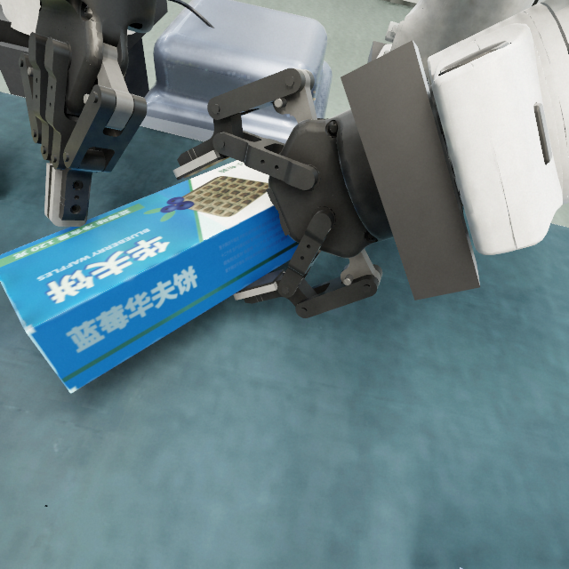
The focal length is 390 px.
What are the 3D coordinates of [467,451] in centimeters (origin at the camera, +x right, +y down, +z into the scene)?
(12.6, 11.5, 26.5)

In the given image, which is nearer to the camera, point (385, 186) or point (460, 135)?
point (460, 135)

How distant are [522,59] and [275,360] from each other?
0.728 feet

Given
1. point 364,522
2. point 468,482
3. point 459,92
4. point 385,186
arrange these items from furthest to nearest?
point 468,482 > point 364,522 > point 385,186 > point 459,92

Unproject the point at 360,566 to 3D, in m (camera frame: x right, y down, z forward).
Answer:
(0.043, 0.159, 0.218)

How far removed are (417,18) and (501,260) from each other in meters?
0.29

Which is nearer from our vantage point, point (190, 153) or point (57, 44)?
point (57, 44)

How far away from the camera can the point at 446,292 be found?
15.4 centimetres

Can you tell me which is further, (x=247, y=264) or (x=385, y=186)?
(x=247, y=264)

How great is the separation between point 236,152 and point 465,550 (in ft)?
0.90

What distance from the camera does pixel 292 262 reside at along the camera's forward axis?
0.24 metres

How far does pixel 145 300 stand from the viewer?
0.22 meters

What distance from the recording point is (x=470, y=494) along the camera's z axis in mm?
249

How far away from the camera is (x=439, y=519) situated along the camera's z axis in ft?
0.78

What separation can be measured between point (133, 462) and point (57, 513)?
4.4 cm

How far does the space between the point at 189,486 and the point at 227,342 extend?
98mm

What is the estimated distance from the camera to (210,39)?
51.2 cm

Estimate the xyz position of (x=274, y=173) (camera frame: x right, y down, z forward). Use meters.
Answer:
(-0.006, -0.064, 0.223)

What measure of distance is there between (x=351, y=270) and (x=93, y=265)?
0.16 m

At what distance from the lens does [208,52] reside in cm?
50.4

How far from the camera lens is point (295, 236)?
0.24m

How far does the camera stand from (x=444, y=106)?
4.80 inches

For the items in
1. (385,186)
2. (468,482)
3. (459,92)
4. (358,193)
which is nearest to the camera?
(459,92)
